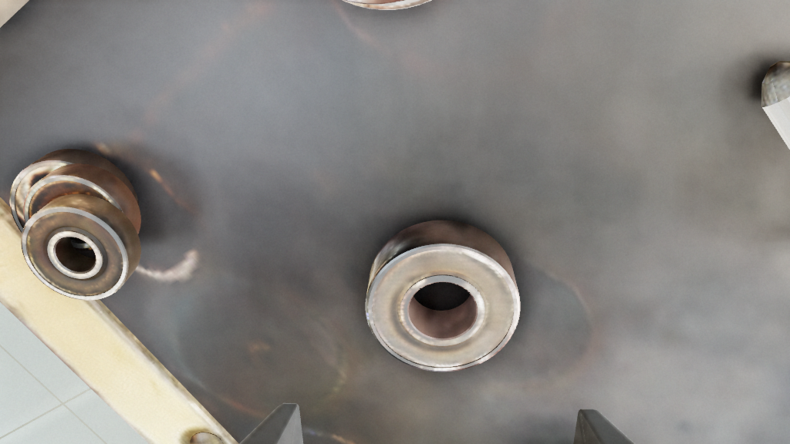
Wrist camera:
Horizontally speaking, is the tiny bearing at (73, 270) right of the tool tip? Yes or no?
No.

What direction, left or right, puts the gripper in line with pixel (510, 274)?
right

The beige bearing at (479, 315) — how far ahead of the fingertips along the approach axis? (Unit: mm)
35

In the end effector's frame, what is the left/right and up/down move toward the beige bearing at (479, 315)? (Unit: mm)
right: 10 / up: 0

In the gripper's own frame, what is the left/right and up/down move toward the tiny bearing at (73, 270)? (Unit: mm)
left: 75 / up: 15

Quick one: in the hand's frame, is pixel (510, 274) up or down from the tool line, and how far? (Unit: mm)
up: 11

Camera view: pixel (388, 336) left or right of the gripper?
left

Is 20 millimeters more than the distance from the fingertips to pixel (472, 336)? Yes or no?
No.

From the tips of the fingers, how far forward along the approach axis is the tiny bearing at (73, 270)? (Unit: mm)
26

